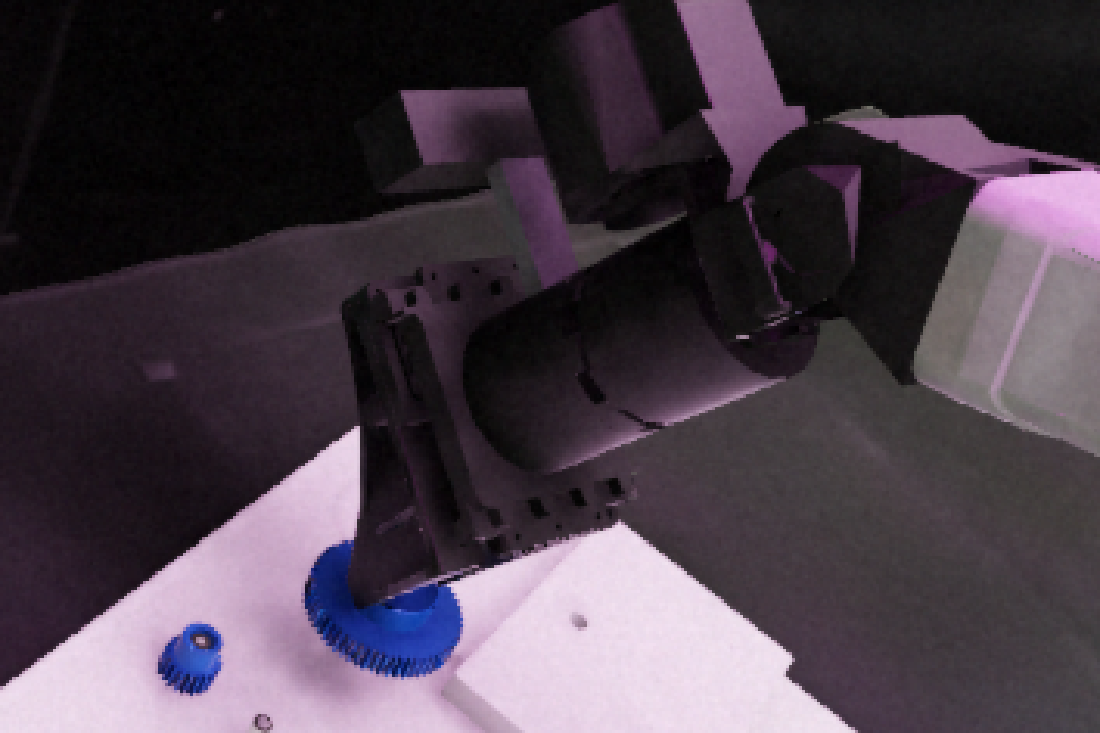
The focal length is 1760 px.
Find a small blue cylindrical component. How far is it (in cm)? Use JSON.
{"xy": [191, 672], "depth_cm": 64.5}
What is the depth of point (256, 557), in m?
0.718
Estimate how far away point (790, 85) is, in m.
2.064
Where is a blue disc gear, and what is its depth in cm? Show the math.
Pixel: (396, 644)
Edge pixels: (304, 581), (453, 650)
Span in the image = √((453 - 304)² + (650 - 581)²) = 164 px
Physical span ≈ 6.1 cm
Depth = focal length · physical span / span in the image = 1760 · 6.1 / 164 = 65.5 cm
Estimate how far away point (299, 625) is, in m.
0.700
